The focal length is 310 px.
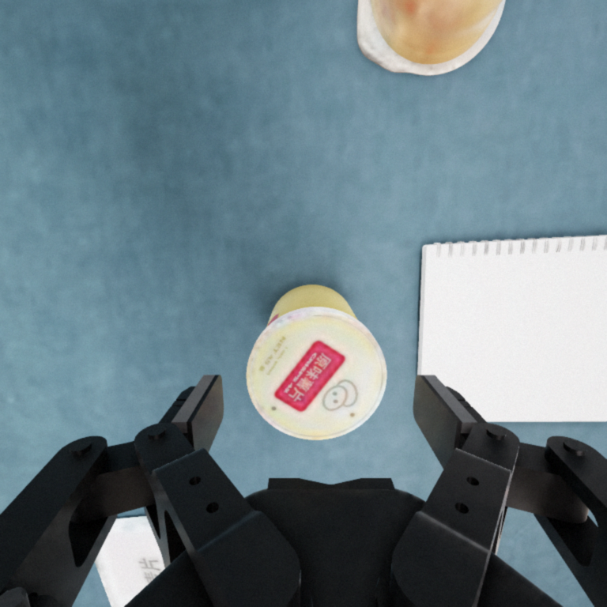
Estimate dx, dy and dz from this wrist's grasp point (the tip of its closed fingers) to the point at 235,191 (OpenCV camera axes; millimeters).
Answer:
(-54, -118, 75)

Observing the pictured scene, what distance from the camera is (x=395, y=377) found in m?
0.252

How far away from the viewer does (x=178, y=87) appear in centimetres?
20.4

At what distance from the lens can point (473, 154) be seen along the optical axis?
213 mm

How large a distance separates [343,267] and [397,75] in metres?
0.129

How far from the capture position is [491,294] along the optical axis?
227 millimetres

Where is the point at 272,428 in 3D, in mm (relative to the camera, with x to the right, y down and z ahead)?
(-26, 106, 263)

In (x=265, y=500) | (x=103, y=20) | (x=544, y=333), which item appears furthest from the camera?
(x=544, y=333)

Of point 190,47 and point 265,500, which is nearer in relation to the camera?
point 265,500

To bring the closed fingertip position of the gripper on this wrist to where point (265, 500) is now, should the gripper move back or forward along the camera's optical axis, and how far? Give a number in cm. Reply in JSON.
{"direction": "back", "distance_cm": 7.3}

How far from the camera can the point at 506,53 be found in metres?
0.199

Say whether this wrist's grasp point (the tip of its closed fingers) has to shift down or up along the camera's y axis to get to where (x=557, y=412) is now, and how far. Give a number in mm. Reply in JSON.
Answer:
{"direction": "down", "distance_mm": 49}

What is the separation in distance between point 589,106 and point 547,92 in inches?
1.20

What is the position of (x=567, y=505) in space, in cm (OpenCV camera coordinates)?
(7.2, 5.5, 8.5)

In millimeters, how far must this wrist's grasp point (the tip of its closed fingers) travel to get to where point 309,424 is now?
31

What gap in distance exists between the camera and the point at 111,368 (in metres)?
0.250

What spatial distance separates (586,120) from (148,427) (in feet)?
1.010

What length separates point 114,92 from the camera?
205mm

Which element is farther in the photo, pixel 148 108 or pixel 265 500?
pixel 148 108

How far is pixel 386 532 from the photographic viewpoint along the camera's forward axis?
2.51 inches

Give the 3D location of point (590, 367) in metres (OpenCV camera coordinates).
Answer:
(0.222, 0.049, 0.240)

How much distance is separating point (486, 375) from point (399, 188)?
0.158m

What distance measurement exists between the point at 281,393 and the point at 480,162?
203 millimetres

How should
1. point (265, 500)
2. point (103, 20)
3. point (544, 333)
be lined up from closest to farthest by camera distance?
1. point (265, 500)
2. point (103, 20)
3. point (544, 333)

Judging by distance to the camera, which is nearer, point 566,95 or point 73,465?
point 73,465

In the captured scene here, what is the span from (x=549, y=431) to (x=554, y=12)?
0.304 m

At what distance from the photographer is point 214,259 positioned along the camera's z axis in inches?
9.05
